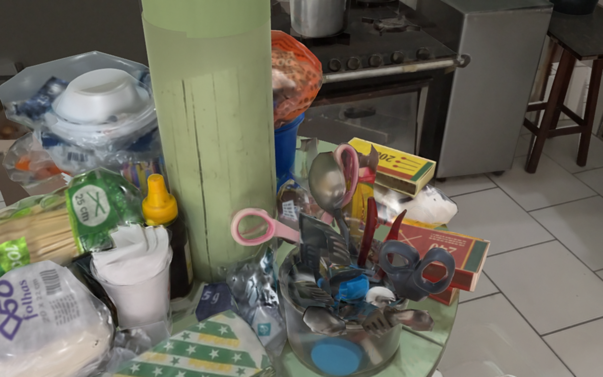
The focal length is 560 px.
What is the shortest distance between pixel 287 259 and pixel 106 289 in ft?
0.579

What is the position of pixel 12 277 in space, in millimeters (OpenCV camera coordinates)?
(-262, 81, 508)

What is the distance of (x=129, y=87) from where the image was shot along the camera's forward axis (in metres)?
0.659

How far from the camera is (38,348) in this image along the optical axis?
0.452 meters

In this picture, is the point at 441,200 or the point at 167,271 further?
the point at 441,200

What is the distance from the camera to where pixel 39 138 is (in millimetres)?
665

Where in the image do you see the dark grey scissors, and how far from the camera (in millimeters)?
(408, 285), 497 millimeters

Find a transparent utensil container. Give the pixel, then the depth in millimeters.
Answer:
(317, 353), 542 millimeters

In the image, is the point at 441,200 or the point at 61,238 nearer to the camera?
the point at 61,238

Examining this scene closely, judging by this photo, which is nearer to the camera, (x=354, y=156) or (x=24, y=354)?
(x=24, y=354)

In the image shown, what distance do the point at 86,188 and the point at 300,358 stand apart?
0.923 feet

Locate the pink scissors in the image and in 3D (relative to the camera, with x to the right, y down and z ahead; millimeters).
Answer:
[278, 229], at (-23, 41, 562)

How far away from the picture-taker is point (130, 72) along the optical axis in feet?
2.330

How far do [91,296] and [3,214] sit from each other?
0.144 meters

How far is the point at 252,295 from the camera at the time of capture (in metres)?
0.572

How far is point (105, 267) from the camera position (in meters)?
0.513

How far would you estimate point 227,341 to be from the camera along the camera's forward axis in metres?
0.521

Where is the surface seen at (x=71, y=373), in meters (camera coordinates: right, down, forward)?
(-0.191, 0.155, 0.468)

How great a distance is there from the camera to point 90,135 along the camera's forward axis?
634 millimetres

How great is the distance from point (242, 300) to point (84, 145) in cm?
25.9

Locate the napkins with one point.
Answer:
(117, 267)
